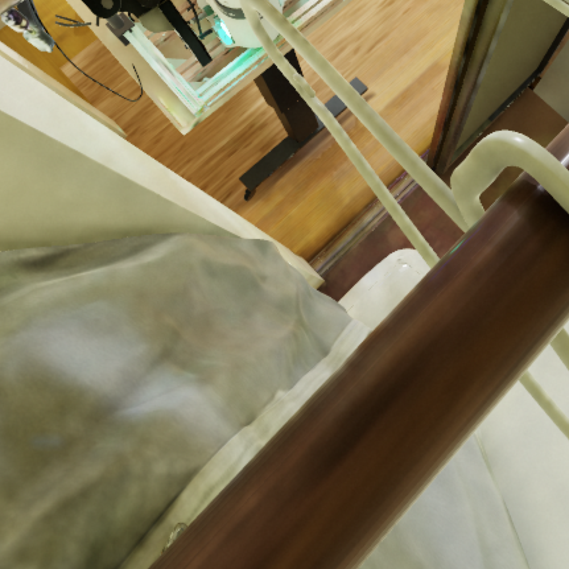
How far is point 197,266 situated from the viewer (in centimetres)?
52.9

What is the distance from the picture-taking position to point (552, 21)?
1263 mm

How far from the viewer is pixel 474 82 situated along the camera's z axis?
1.049 metres

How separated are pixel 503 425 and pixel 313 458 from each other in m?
0.761

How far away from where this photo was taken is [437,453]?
110 millimetres

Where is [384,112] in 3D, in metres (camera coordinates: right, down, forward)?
(0.431, -0.733, 1.935)

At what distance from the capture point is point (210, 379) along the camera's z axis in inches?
13.50

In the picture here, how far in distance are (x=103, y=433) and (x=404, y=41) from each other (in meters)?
2.084

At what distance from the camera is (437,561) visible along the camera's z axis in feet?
1.240

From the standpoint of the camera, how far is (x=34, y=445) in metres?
0.253

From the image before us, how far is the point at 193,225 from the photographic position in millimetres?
626

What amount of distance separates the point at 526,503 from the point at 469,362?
0.550 m

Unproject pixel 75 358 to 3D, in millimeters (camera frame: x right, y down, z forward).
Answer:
(-104, 30, 310)
